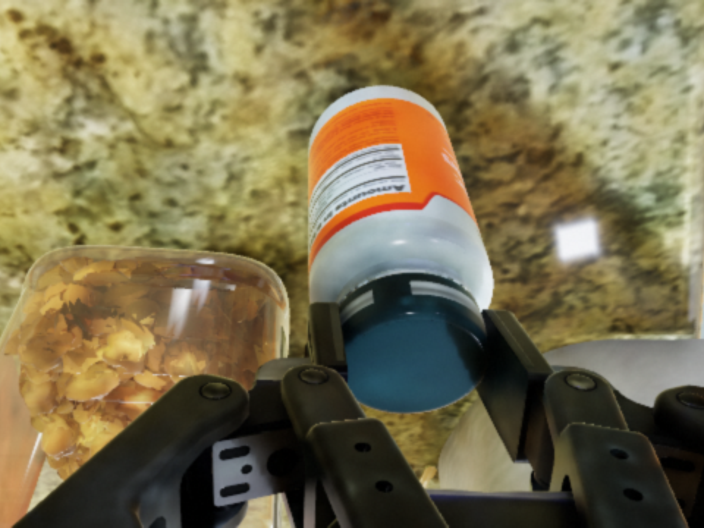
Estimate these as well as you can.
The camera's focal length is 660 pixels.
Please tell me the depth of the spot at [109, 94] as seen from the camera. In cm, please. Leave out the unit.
23.3

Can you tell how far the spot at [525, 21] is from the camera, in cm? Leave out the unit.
22.6

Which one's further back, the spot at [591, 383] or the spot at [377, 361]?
spot at [377, 361]

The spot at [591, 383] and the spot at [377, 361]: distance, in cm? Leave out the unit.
5.1

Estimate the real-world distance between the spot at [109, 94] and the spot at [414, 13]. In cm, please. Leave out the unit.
11.1

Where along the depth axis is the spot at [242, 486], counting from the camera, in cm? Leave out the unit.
12.0

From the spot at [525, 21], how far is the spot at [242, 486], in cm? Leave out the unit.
17.9

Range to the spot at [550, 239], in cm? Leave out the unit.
28.8

